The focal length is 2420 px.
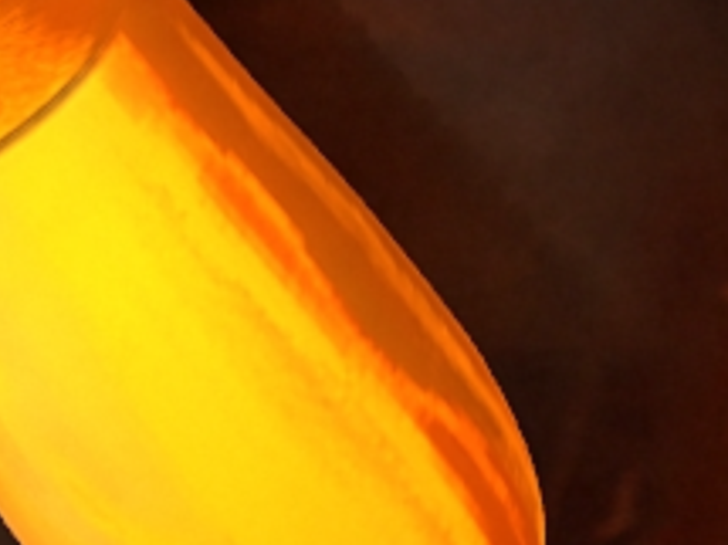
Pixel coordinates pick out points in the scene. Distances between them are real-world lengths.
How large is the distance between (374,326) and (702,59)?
0.176 feet

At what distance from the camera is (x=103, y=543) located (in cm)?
25.6

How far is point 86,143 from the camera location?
0.230 meters

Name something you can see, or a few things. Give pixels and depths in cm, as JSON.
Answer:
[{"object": "thick orange carrot chunk", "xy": [191, 326], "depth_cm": 24.1}]

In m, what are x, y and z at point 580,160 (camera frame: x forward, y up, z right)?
(0.289, 0.013, 0.026)

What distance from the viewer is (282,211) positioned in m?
0.248

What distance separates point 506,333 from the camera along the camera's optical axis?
30.7 cm

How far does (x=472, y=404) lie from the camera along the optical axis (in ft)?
0.882

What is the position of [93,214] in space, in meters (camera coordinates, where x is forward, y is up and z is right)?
(0.232, 0.006, -0.026)

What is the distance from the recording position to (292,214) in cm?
24.9

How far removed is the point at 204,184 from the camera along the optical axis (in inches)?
9.42

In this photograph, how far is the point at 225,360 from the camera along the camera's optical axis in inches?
9.59
